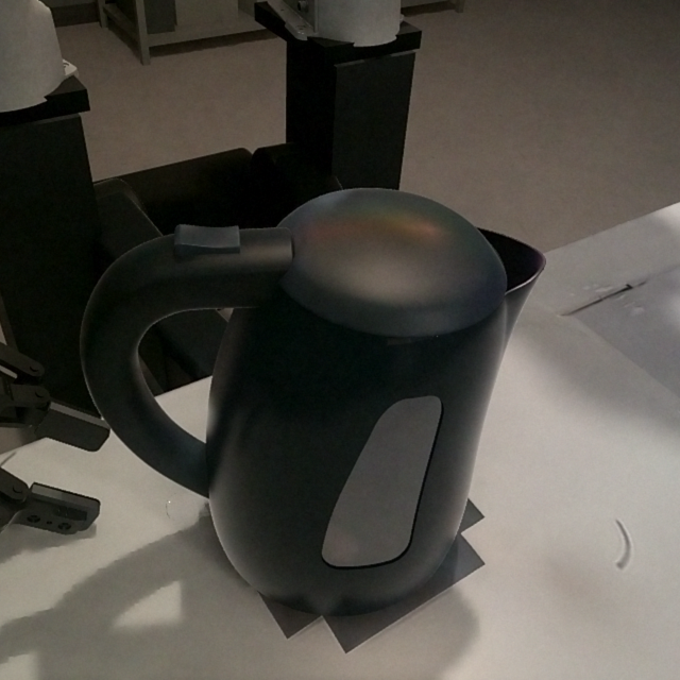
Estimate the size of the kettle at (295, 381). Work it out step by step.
True size ≈ 19.6 cm
Endpoints: (84, 312), (479, 442)
Size in pixels = √((479 − 84)² + (442 − 312)²) = 416 px
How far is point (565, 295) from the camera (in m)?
0.670
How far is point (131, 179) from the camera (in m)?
1.339
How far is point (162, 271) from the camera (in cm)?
32.3
